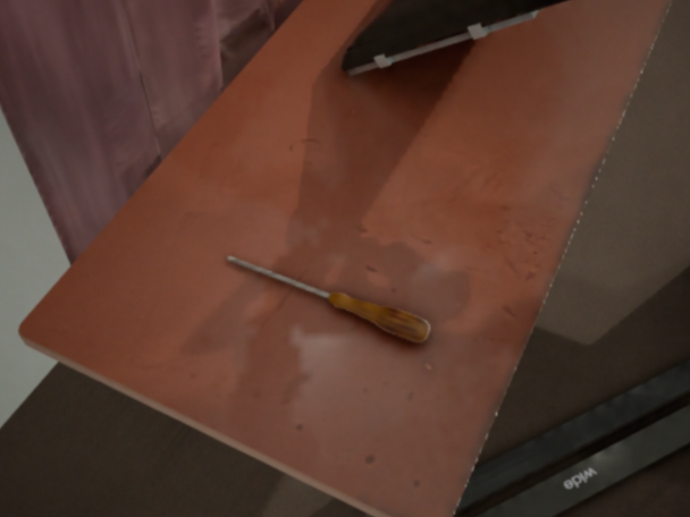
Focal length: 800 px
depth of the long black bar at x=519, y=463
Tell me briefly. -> 116.5 cm or so.
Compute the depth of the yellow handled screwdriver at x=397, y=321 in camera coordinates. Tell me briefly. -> I'd estimate 74.5 cm.
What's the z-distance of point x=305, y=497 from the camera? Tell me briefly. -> Around 115.0 cm.
